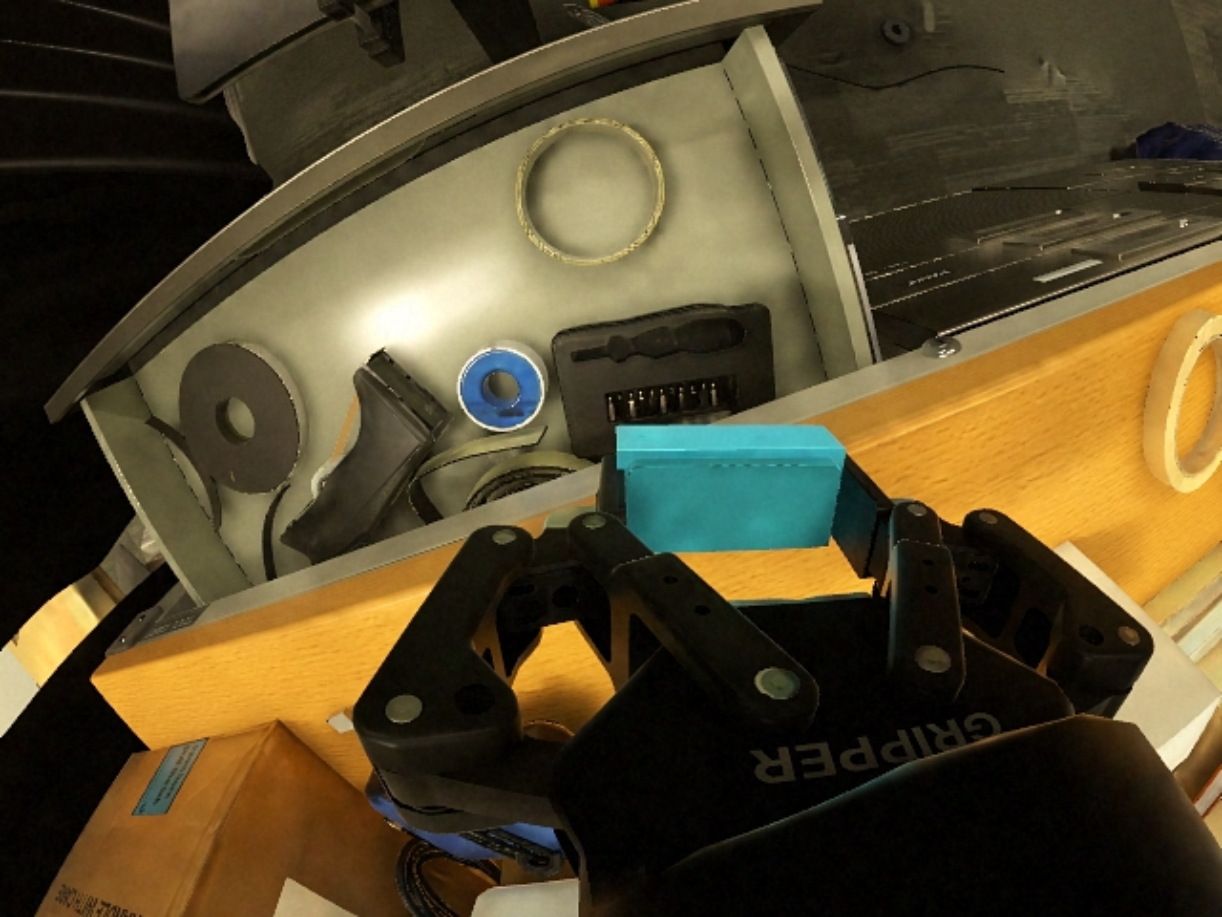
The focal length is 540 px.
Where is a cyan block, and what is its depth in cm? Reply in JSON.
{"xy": [776, 507], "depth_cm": 14.3}
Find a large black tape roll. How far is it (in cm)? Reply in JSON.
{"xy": [281, 453], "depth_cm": 33.5}
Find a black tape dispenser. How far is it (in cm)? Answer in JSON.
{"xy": [344, 497], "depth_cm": 32.0}
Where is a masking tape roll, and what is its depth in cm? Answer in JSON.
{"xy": [1173, 350], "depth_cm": 16.2}
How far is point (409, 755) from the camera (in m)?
0.061
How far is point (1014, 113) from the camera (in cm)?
88.7
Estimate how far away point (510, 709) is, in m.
0.067
